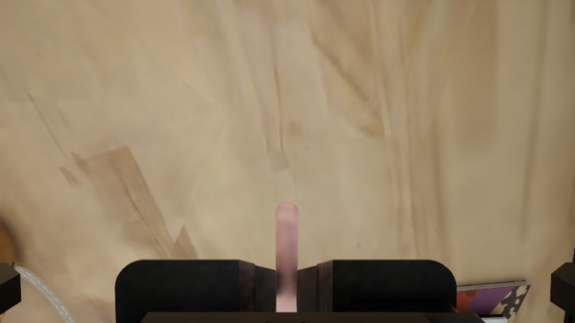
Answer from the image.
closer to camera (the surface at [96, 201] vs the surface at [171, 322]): the surface at [171, 322]
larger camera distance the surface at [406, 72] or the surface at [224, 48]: the surface at [406, 72]
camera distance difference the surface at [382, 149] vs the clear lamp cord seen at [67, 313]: 54 mm
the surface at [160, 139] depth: 311 mm
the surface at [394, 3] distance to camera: 311 mm
